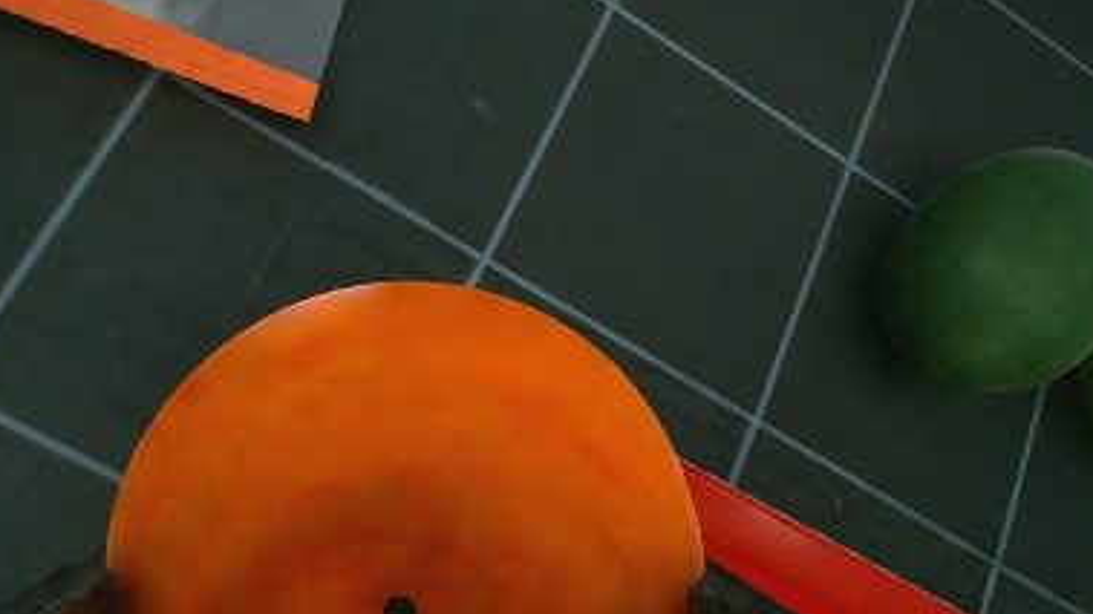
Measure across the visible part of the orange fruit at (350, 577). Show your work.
Real size: about 7.5 cm
Endpoints: (115, 608), (700, 532)
Size in pixels = sqrt((700 - 115)^2 + (608 - 532)^2) = 590 px
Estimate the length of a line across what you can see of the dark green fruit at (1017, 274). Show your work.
Real size: about 6.7 cm
Endpoints: (934, 191), (1092, 349)
Size in pixels = sqrt((1092 - 934)^2 + (349 - 191)^2) = 223 px
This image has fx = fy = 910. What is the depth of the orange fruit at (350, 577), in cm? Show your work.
Distance = focal length * real size / size in pixels = 910 * 7.5 / 590 = 11.6 cm
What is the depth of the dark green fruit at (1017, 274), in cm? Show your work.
Distance = focal length * real size / size in pixels = 910 * 6.7 / 223 = 27.3 cm
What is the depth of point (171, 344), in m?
0.25
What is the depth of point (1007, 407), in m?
0.34
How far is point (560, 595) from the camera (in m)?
0.11
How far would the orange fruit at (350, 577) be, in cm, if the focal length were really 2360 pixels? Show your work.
Distance = focal length * real size / size in pixels = 2360 * 7.5 / 590 = 30.0 cm
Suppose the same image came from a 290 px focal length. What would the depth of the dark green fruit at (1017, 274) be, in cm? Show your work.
Distance = focal length * real size / size in pixels = 290 * 6.7 / 223 = 8.7 cm
